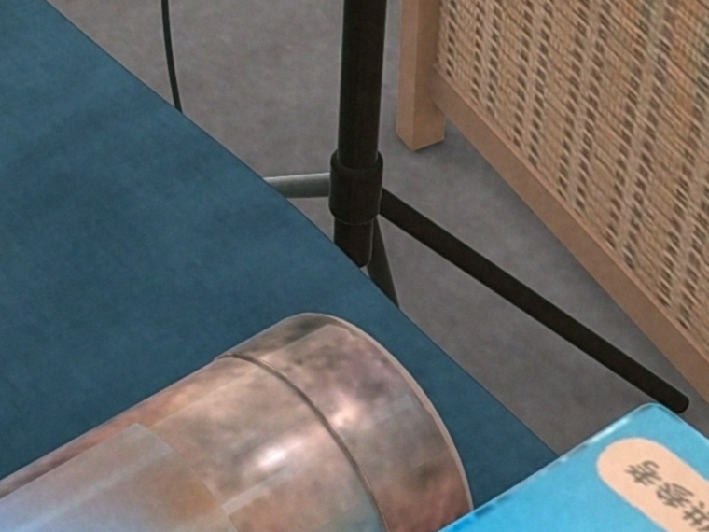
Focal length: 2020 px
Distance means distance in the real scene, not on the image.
distance from point (606, 168) to point (155, 410) is roughly 1.0 m
Checking point (606, 168) against point (450, 524), the farther from the camera turns out to be point (606, 168).
The estimated distance from point (450, 524) to point (517, 115) is 1.1 m.
Measured point to point, point (298, 369) and point (685, 329) are 1.0 m apart.
Measured from the camera, point (517, 115) is 1.4 m away.
